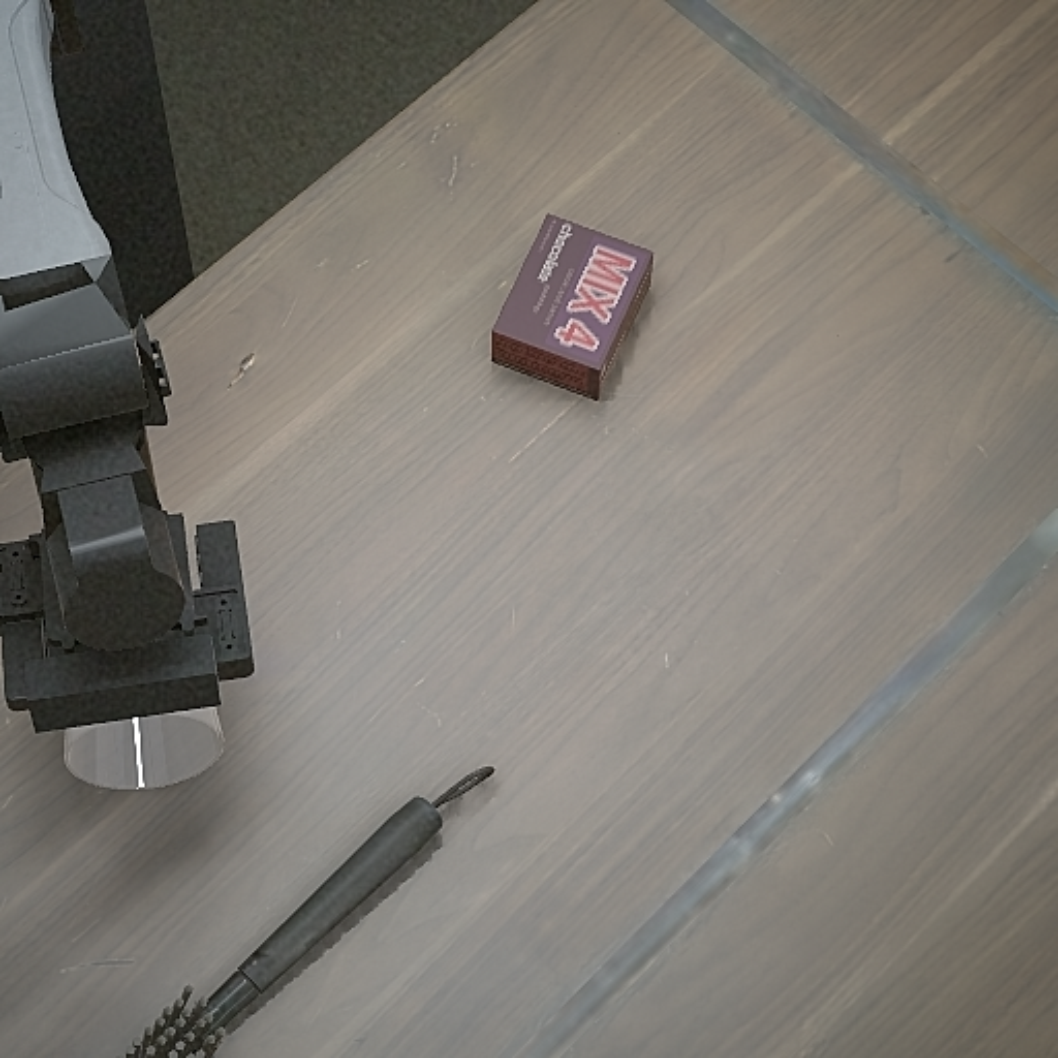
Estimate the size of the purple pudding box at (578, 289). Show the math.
Actual size ≈ 9.3 cm
Edge pixels: (538, 379), (604, 233)
Apparent size = √((604 − 538)² + (379 − 233)²) = 160 px
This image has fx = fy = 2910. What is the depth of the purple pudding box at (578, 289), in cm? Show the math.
Depth = focal length × actual size ÷ apparent size = 2910 × 9.3 ÷ 160 = 169.1 cm
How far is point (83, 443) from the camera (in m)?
1.370
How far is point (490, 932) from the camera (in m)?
1.546
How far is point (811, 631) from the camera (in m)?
1.622
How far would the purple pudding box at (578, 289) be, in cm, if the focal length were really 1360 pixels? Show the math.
Depth = focal length × actual size ÷ apparent size = 1360 × 9.3 ÷ 160 = 79.1 cm
